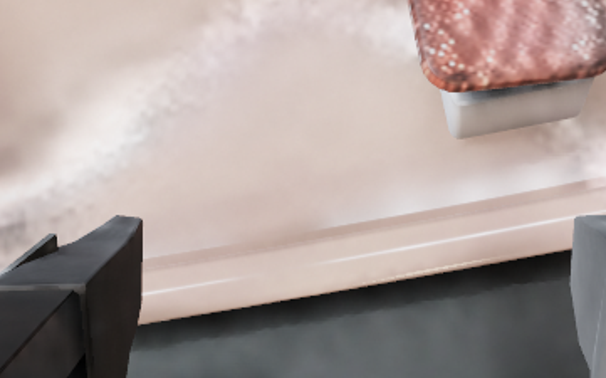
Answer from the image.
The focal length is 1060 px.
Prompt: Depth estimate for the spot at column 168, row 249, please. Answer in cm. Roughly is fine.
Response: 25 cm

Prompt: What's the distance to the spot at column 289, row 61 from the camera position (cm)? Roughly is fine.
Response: 26 cm

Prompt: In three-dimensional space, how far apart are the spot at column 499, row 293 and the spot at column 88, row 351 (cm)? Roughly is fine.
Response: 13 cm

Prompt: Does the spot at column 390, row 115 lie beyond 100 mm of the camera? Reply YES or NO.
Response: YES

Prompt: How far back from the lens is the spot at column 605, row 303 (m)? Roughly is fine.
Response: 0.13 m

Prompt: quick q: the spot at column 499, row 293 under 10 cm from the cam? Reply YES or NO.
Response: NO

